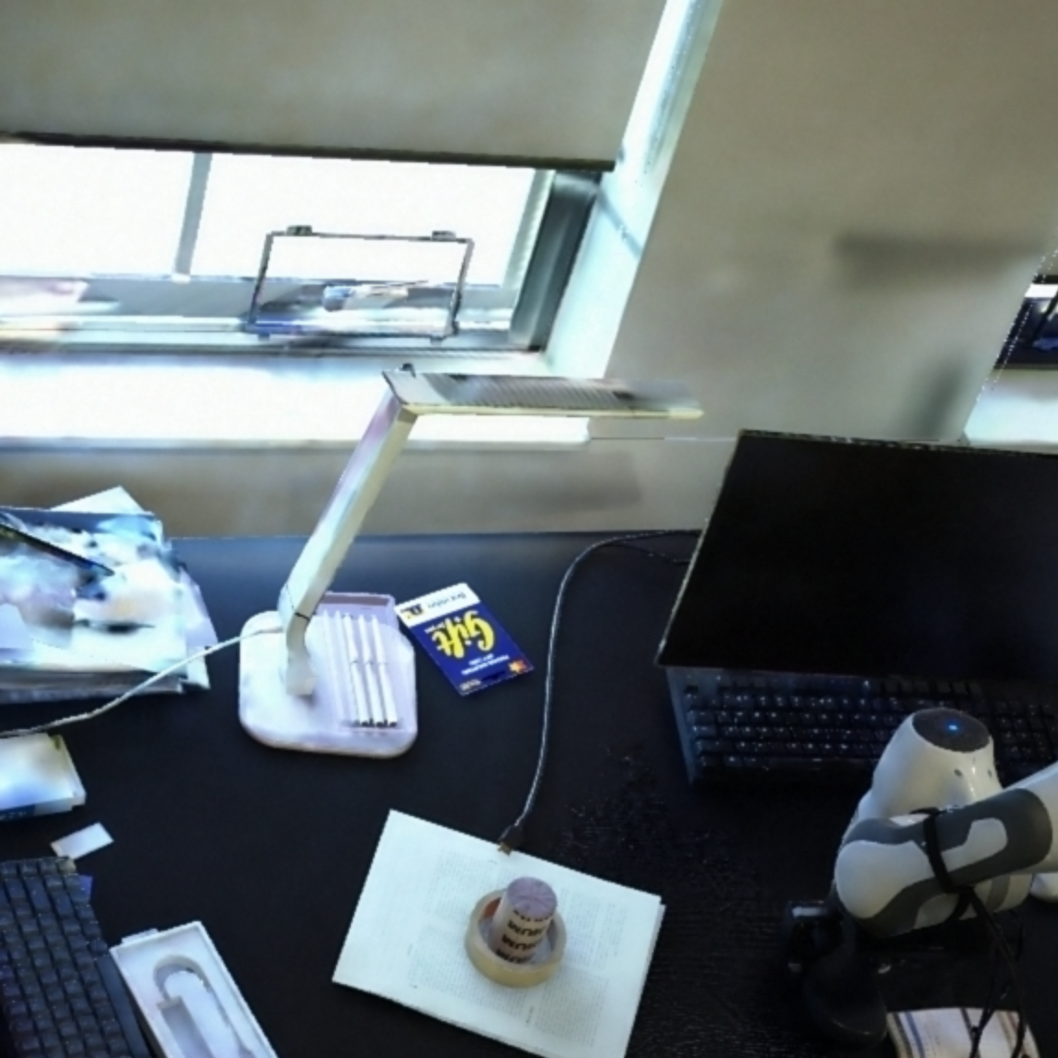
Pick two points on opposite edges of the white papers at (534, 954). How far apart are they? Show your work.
Real size ~ 28.3 cm
Edge pixels: (360, 896), (642, 990)
Apparent size = sqrt((642 - 360)**2 + (990 - 896)**2) = 297 px
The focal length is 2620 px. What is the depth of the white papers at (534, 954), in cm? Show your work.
Distance from the camera = focal length * real size / apparent size = 2620 * 28.3 / 297 = 249.6 cm
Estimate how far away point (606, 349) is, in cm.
292.6
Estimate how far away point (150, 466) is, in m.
2.87
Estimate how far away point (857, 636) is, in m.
2.71
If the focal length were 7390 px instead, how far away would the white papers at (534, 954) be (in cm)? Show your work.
Distance from the camera = focal length * real size / apparent size = 7390 * 28.3 / 297 = 704.2 cm
